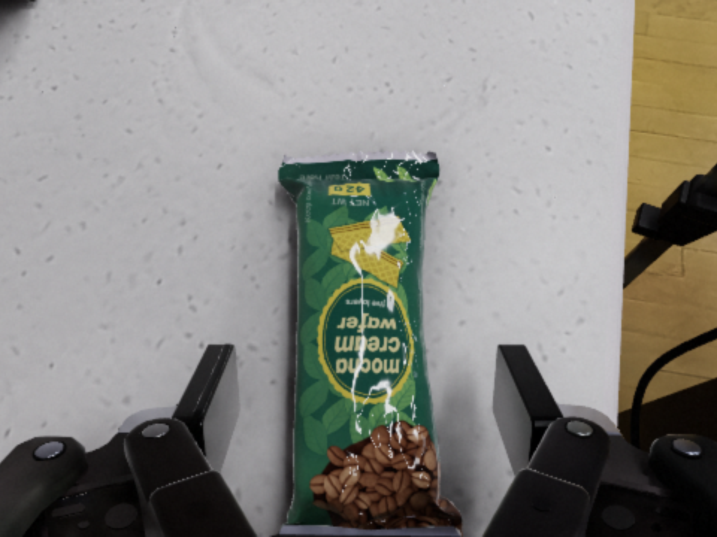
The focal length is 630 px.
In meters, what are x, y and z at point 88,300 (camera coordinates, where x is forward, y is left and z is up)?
(0.212, 0.091, -0.011)

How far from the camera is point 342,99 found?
0.237 meters

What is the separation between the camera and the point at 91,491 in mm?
116

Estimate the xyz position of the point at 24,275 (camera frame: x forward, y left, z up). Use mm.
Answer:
(216, 115, -2)

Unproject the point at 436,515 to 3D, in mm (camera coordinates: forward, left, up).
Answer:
(167, -21, -66)

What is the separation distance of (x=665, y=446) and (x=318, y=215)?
11.7 centimetres

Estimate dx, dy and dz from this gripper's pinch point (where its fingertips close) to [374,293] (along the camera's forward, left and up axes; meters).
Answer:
(0.009, -0.002, 0.019)

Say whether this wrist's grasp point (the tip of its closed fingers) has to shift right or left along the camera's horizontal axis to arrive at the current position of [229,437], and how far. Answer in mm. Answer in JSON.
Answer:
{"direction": "left", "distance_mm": 35}

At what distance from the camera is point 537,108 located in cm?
23.3

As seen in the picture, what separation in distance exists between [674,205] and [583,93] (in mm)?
158

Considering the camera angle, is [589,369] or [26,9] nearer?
[589,369]

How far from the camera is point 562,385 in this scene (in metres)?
0.197

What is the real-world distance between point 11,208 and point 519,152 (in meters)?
0.184

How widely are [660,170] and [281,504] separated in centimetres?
119.1

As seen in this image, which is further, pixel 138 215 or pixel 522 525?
pixel 138 215

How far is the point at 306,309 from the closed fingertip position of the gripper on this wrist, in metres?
0.024

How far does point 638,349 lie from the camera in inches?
42.07

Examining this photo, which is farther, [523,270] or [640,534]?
[523,270]

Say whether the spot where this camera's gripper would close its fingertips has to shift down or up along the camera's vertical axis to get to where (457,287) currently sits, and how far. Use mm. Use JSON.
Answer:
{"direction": "up", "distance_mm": 20}

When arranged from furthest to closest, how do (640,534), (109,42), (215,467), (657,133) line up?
(657,133)
(109,42)
(215,467)
(640,534)

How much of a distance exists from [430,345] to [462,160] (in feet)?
0.228

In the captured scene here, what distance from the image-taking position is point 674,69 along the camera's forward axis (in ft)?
4.143

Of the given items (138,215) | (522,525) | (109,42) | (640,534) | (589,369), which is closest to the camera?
(522,525)

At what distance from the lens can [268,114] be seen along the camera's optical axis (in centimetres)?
23.5

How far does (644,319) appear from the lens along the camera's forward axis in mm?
1086

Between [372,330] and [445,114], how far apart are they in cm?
9.7

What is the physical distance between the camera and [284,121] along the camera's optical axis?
0.234 metres
